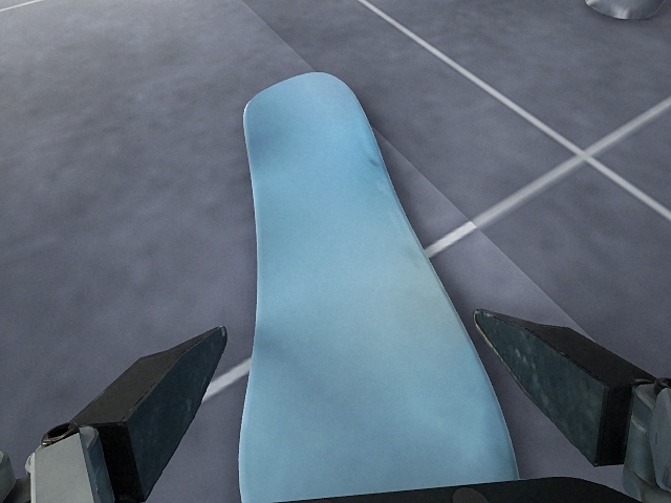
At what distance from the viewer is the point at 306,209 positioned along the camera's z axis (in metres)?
0.154

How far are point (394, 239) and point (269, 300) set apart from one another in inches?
2.46

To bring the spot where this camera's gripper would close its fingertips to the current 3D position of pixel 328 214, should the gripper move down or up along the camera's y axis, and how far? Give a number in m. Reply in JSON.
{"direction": "up", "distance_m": 0.045}

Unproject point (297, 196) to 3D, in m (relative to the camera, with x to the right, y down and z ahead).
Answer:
(-0.019, -0.028, 0.158)

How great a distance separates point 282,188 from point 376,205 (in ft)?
0.162

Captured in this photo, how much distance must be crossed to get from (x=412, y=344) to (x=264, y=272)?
0.069m

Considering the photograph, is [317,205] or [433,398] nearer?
[433,398]

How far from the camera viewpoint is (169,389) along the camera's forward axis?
0.261 feet

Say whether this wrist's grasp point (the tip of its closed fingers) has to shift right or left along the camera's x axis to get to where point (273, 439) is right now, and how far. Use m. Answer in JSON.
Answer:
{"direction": "left", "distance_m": 0.027}

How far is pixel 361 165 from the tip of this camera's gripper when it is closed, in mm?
81

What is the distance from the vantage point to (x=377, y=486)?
3.96 inches

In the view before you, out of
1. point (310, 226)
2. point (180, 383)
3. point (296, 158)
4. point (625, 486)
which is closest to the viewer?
point (625, 486)

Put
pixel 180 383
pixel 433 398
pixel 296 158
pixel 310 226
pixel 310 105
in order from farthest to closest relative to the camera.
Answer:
1. pixel 310 105
2. pixel 296 158
3. pixel 310 226
4. pixel 433 398
5. pixel 180 383

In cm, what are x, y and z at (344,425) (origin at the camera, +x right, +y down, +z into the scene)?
(0.3, 6.1, 10.9)

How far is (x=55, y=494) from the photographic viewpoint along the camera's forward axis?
39 millimetres

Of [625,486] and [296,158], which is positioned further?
[296,158]

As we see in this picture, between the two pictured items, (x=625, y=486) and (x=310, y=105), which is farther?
(x=310, y=105)

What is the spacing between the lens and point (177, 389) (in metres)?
0.084

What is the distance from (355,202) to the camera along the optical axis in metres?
0.155

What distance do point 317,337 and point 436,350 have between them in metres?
0.047

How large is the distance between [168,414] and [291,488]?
0.167 feet

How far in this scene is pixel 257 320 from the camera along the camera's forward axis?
130mm

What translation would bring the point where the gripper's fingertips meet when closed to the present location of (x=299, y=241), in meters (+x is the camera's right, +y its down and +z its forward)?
(-0.023, -0.032, 0.010)

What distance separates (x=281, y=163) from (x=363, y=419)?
128 mm

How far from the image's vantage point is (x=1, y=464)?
2.08 inches

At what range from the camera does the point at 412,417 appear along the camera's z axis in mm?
110

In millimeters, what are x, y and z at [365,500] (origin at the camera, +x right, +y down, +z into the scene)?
(4, 34, 42)
